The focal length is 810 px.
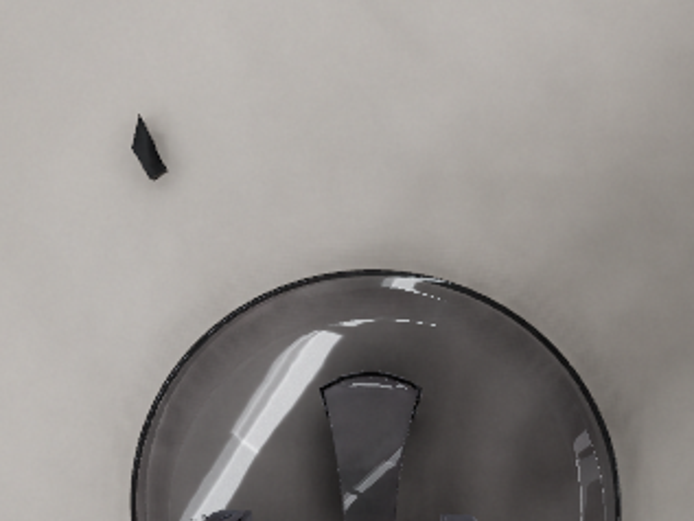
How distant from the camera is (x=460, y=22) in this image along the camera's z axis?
183mm

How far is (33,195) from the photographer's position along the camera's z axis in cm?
18.8

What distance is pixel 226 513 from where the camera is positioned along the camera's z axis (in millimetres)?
149

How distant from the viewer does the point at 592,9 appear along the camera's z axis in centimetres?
18.0

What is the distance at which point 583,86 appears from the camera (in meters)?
0.180

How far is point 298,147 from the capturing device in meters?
0.184

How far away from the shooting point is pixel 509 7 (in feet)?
0.597

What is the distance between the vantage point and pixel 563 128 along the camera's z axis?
17.9 cm

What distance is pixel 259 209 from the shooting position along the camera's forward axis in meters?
0.184
